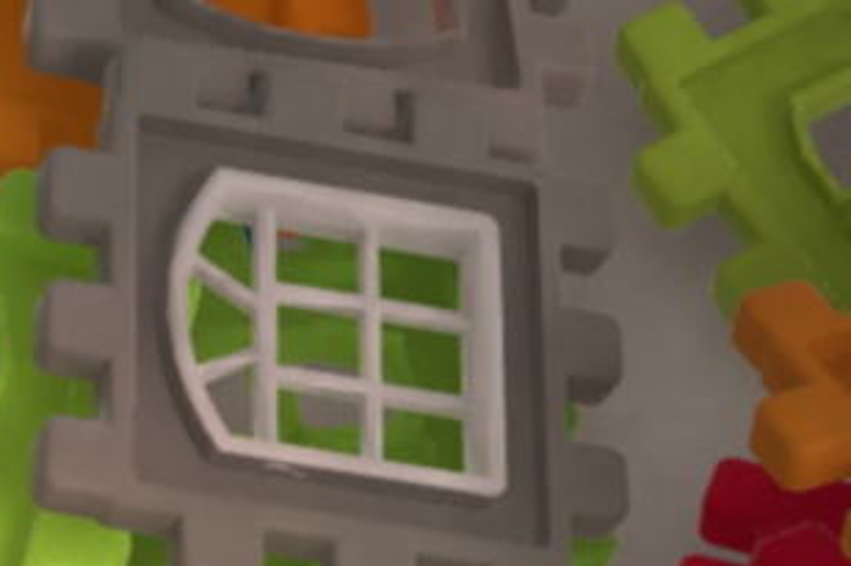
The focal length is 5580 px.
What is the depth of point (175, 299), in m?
0.50
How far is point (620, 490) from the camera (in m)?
0.51
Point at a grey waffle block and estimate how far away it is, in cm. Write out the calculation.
Position in the image: (396, 528)
Opposite edges: (36, 300), (612, 392)
Size in the image = sqrt((612 - 36)^2 + (392 - 300)^2) = 583 px
Actual size: about 5.6 cm
Depth = focal length * actual size / size in the image = 5580 * 5.6 / 583 = 53.6 cm
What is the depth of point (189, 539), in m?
0.49
